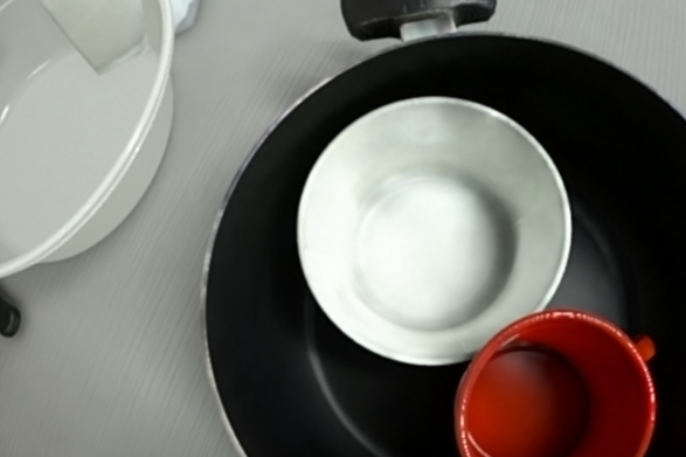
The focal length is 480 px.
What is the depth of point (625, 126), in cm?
24.4
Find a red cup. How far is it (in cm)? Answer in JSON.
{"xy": [583, 442], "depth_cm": 22.3}
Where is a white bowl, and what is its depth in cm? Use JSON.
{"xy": [422, 257], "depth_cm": 27.6}
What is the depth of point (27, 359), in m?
0.25
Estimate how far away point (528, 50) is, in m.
0.23
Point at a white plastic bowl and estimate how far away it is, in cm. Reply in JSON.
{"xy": [12, 119], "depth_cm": 33.7}
